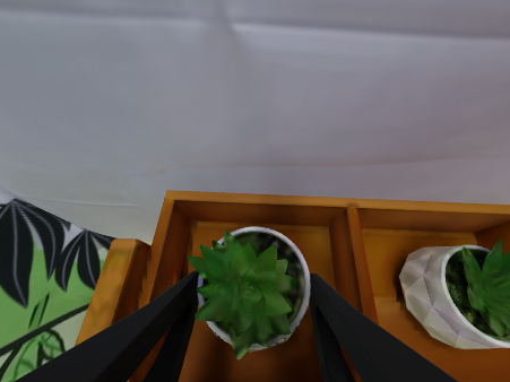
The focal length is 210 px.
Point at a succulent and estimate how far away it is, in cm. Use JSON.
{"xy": [231, 291], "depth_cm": 8.6}
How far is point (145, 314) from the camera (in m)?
0.066
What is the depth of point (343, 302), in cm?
7.6
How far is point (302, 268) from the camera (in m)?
0.105
